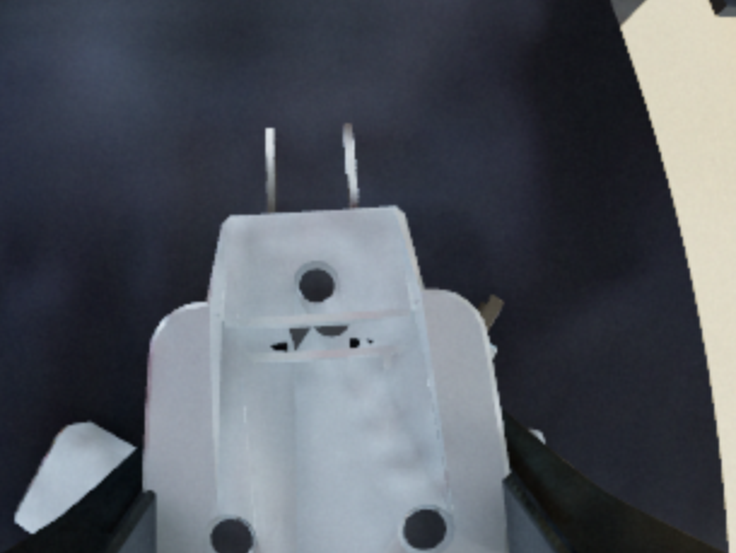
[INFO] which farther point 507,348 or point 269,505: Point 507,348
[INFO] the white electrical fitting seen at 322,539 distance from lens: 71 mm
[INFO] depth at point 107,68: 230 mm
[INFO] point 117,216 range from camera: 222 mm
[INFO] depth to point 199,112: 235 mm
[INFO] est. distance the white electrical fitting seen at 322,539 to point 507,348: 182 mm
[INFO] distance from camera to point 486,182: 254 mm
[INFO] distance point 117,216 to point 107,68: 62 mm
